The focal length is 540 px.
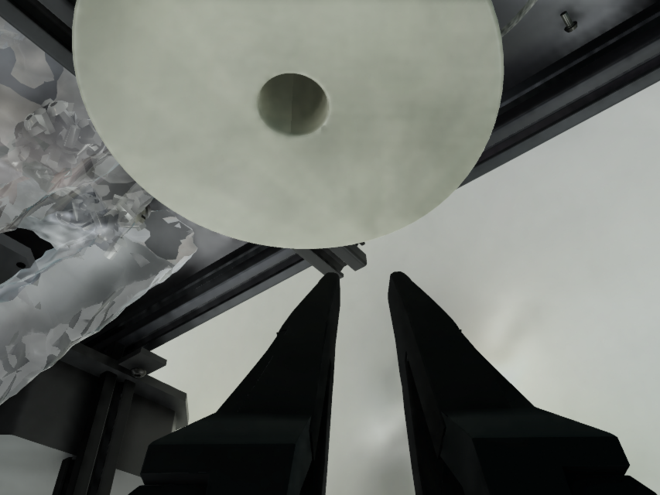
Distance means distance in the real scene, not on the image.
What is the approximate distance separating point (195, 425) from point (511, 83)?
0.192 metres

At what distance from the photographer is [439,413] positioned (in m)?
0.105

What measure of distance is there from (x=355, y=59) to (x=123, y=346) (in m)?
0.255

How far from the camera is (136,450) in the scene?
0.307m

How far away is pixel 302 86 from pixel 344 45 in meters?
0.037

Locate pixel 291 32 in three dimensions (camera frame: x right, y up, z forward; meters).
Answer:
(-0.008, 0.047, 0.118)

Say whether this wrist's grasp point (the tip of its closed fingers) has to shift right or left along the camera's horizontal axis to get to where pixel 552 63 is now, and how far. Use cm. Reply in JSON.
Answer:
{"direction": "right", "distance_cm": 8.2}

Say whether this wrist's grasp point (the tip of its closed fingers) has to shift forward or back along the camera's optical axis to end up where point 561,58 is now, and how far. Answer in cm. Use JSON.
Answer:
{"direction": "forward", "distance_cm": 6.0}

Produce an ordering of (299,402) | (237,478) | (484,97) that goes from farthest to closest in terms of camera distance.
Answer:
(484,97)
(299,402)
(237,478)

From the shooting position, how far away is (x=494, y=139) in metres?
0.222

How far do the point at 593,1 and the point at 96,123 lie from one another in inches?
7.20

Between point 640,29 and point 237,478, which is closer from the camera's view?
point 237,478

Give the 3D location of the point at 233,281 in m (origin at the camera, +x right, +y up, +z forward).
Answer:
(-0.050, -0.018, 0.282)

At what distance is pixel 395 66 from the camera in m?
0.124

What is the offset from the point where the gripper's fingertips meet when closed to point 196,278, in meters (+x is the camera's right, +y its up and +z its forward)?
(-0.085, 0.000, 0.145)

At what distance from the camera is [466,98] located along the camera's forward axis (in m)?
0.130

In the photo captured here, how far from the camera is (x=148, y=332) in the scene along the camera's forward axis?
1.023 feet

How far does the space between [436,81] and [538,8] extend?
4.22 inches

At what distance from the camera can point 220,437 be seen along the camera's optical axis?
9.0 cm

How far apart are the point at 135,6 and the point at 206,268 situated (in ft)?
0.650

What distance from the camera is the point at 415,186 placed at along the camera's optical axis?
0.150 metres

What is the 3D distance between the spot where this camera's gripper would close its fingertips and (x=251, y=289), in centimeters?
14.1

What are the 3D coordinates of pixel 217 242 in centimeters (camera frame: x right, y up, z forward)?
(-6.0, 0.3, 28.9)

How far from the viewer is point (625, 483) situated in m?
0.082

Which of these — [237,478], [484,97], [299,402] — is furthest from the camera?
[484,97]

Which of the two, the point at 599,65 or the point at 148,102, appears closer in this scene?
the point at 148,102

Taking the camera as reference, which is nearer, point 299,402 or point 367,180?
point 299,402
